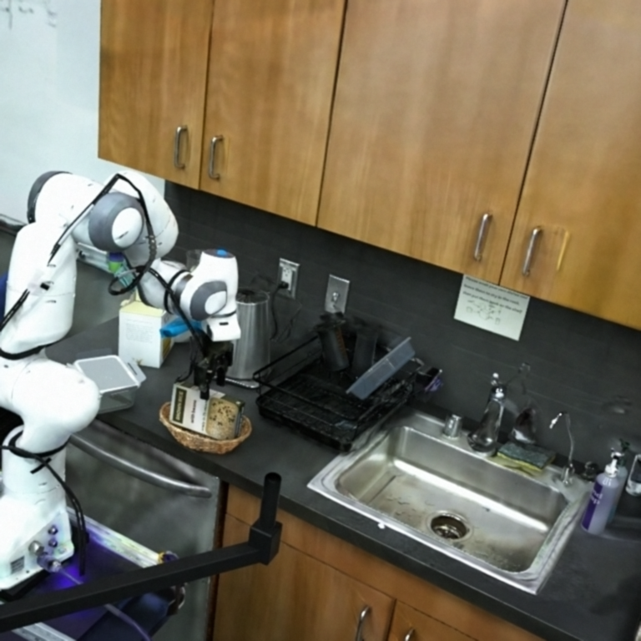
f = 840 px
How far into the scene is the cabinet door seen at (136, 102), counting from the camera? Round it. approx. 2.1 meters
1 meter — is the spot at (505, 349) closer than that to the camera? no
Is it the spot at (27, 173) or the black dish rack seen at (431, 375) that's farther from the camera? the spot at (27, 173)
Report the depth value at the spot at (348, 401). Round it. approx. 2.2 meters
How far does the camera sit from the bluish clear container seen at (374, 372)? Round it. approx. 2.1 meters
